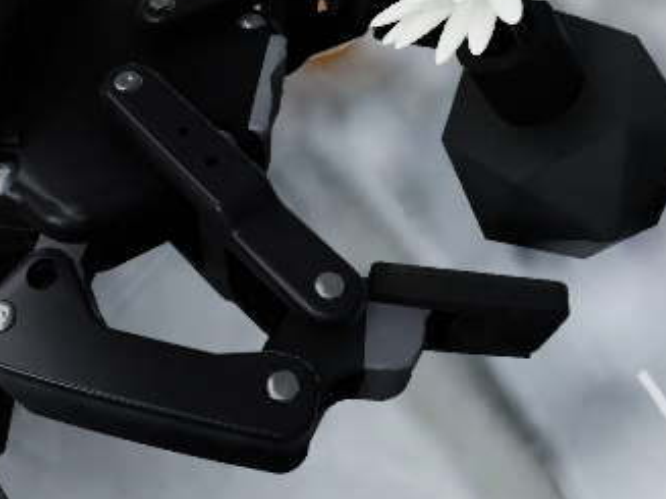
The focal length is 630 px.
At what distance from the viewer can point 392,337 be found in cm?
10.3

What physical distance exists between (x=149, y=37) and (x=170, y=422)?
3.35 inches

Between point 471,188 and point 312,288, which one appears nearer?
point 312,288

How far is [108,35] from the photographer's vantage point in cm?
13.1

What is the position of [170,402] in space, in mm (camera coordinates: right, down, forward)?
(-24, 22, 89)

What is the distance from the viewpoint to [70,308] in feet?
0.310

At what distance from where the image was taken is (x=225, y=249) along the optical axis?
11.1 cm

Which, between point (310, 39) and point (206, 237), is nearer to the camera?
point (206, 237)

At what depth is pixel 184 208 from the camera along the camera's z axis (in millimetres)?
123

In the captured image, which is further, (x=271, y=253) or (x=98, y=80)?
(x=98, y=80)

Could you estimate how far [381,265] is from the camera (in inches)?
4.21

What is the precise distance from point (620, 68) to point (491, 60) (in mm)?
29

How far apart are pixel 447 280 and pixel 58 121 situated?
3.25 inches

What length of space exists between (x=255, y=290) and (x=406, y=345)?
0.120 feet

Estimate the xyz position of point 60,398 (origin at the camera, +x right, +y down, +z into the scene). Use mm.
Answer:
(-45, 23, 93)

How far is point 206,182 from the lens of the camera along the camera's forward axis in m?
0.105

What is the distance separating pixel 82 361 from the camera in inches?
3.56
